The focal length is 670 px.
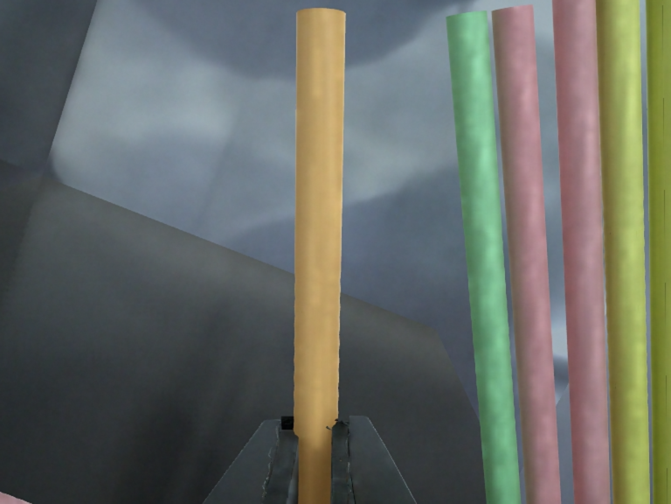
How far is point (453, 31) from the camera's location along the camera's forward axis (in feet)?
0.317

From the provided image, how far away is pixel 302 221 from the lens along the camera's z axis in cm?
8.4

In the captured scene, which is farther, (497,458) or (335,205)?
(497,458)

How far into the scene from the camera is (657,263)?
10.6cm

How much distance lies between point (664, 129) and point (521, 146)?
0.022 m

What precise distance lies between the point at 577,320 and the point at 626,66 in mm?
39

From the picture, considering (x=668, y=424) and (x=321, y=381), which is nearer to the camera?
(x=321, y=381)

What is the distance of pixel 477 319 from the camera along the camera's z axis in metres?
0.108

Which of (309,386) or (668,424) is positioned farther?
(668,424)

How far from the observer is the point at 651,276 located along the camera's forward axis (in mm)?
108

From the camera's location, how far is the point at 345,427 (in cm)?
8.8

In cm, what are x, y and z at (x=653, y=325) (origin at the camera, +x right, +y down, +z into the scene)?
(5.2, 1.2, 11.0)

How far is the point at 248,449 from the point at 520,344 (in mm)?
49

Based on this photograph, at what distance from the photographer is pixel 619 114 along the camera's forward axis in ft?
0.326

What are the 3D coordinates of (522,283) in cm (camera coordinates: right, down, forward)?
(2.9, 0.5, 10.6)

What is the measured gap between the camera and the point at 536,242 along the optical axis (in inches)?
4.07
